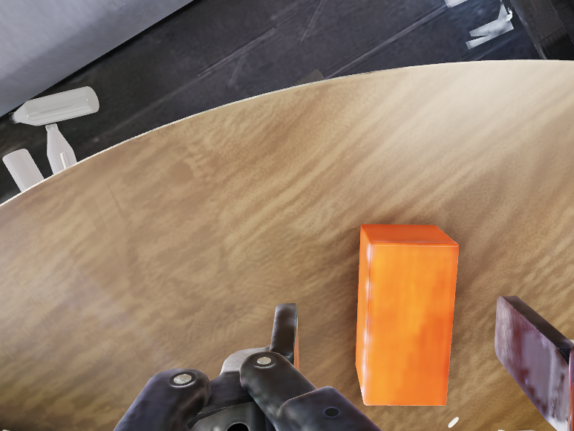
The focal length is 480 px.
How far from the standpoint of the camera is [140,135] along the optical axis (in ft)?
0.59

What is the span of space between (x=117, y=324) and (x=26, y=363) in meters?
0.04

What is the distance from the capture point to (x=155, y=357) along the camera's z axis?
19.7 centimetres

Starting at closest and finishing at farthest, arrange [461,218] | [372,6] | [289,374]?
[289,374] < [461,218] < [372,6]

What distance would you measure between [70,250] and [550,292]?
188 mm

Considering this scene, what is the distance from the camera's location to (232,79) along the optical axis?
1214 mm

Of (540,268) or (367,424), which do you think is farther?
(540,268)

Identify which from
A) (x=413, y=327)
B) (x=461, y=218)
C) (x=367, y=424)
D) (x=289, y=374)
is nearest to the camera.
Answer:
(x=367, y=424)

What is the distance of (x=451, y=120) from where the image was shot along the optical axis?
17.4 cm

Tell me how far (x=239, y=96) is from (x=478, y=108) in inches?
43.23

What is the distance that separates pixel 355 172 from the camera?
0.588 feet

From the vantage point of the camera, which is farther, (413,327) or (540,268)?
(540,268)

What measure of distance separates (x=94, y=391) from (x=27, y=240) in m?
0.07

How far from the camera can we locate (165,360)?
197 millimetres

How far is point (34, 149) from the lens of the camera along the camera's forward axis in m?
1.26

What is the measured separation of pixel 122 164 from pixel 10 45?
869 millimetres

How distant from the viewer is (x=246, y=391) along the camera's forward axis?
11.4 centimetres

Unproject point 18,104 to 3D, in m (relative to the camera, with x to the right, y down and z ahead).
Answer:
(-0.609, -0.253, 1.120)

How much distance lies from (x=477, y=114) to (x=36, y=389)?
20.5cm

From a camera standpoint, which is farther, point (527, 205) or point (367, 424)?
point (527, 205)

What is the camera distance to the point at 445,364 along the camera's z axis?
164mm

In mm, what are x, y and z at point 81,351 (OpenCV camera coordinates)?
(-82, 54, 198)

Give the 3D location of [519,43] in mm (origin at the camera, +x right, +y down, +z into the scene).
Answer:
(584, -432, 1176)
